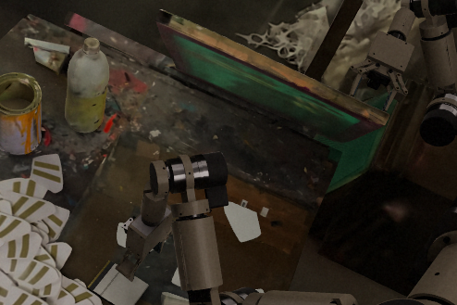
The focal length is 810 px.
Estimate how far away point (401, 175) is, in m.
2.350
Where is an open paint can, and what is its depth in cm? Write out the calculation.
Position in the image: (8, 135)
Endpoints: (15, 72), (15, 154)
Apparent span = 154 - 72 = 82 px
Real span: about 17.3 cm
Distance = focal length * real span / apparent span = 810 * 17.3 / 82 = 170.9 cm
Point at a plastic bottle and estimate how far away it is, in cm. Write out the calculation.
Position in the image: (80, 95)
Endpoints: (67, 87), (107, 90)
Apparent span = sqrt((107 - 67)^2 + (90 - 87)^2) = 40 px
Real span: about 8.4 cm
Distance = focal length * real span / apparent span = 810 * 8.4 / 40 = 170.1 cm
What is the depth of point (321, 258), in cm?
275.6
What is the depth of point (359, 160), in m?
2.418
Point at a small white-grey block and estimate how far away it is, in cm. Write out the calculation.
Position in the image: (123, 296)
Endpoints: (98, 274), (138, 300)
Apparent span = sqrt((138 - 98)^2 + (300 - 274)^2) = 48 px
Real span: about 9.6 cm
Distance = focal length * real span / apparent span = 810 * 9.6 / 48 = 162.0 cm
